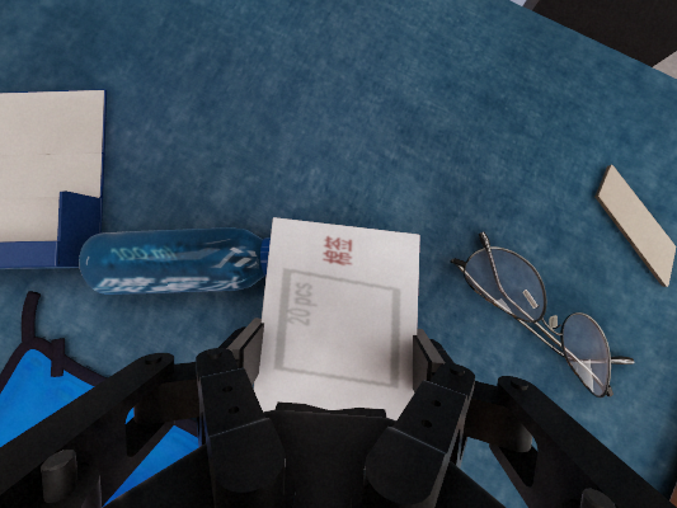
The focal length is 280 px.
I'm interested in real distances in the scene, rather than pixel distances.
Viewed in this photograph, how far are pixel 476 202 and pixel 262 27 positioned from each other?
0.717ft

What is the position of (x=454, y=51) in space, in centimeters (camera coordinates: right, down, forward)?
(9.1, -15.9, 21.7)

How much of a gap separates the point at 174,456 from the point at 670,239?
1.277 ft

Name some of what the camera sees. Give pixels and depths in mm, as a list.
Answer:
- beige slab (625, 212): 201 mm
- eyeglasses (498, 286): 185 mm
- blue bottle (125, 267): 171 mm

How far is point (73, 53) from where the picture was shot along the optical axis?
22.6 centimetres

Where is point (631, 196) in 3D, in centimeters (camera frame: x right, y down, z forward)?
(21.5, -4.2, 20.2)

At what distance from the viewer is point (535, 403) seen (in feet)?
0.271

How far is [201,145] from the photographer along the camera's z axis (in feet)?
0.716

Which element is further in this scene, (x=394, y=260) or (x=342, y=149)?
(x=342, y=149)

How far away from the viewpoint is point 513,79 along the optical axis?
0.214 meters

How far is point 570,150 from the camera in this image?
0.210 meters

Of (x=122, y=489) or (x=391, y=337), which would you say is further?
(x=122, y=489)

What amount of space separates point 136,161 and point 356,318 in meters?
0.213

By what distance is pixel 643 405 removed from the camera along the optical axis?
196 millimetres

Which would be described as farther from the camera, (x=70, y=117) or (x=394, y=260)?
(x=70, y=117)

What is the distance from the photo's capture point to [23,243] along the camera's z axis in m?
0.182

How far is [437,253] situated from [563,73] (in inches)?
6.75

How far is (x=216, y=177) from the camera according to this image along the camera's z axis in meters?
0.216
